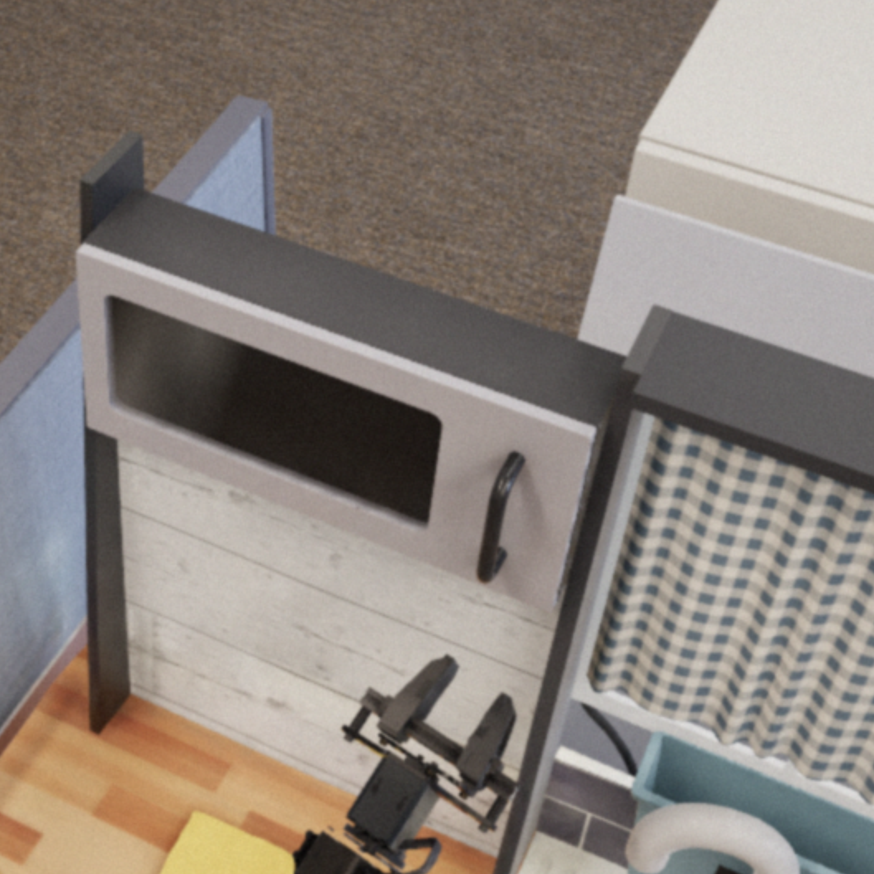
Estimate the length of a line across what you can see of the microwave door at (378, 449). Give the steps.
Actual size ≈ 31.7 cm
Endpoints: (81, 342), (574, 520)
Size in pixels = √((574 - 81)² + (520 - 342)²) = 524 px
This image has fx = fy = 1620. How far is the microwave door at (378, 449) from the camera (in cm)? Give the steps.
Distance from the camera = focal length × actual size / size in pixels = 1620 × 31.7 / 524 = 98.0 cm
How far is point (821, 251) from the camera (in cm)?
152.6
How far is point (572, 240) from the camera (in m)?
2.586
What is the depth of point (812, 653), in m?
0.954
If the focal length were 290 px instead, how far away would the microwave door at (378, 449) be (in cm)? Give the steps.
Distance from the camera = focal length × actual size / size in pixels = 290 × 31.7 / 524 = 17.5 cm
